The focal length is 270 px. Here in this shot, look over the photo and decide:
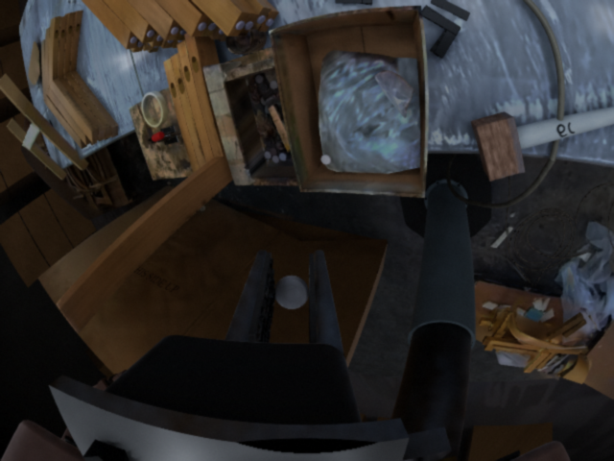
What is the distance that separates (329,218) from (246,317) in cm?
147.3

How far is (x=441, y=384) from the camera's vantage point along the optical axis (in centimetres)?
42.7

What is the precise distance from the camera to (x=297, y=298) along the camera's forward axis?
0.128 metres

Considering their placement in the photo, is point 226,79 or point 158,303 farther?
point 158,303

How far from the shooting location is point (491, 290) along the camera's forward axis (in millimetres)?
1201

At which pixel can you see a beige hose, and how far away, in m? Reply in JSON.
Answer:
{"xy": [555, 49], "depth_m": 0.204}

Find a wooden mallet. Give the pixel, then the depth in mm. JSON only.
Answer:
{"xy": [502, 139], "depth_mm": 310}

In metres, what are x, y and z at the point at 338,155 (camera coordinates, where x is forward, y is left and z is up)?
(0.407, -0.048, 0.116)

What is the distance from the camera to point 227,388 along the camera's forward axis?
0.066ft

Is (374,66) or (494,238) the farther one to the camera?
(494,238)

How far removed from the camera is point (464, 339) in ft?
1.679

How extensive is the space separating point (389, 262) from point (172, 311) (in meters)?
1.180

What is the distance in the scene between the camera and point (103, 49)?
569 millimetres

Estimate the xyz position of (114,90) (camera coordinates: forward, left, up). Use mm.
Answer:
(648, 621, 450)

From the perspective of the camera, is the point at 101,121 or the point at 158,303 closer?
the point at 101,121

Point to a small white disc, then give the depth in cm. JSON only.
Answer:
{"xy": [293, 285], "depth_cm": 12.7}

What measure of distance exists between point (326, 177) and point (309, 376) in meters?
0.417

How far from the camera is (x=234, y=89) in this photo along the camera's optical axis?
43.0cm

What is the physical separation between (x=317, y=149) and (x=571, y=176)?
4.101 feet

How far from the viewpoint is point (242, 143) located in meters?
0.469
